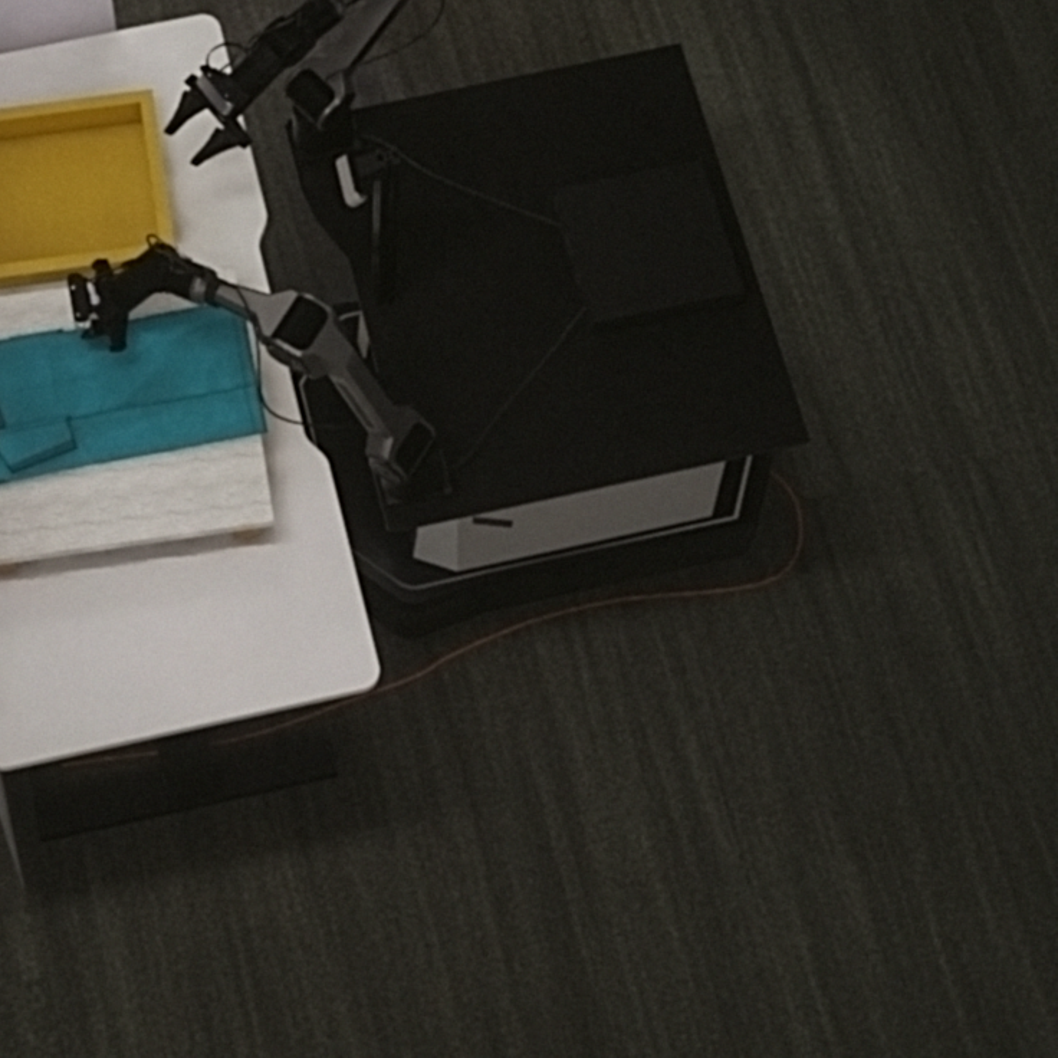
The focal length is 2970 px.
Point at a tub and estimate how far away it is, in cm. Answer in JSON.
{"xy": [89, 164], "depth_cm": 477.7}
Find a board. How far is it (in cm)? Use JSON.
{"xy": [39, 515], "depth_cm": 440.6}
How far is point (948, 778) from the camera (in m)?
5.107
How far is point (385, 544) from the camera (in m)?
5.077
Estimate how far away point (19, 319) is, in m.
4.546
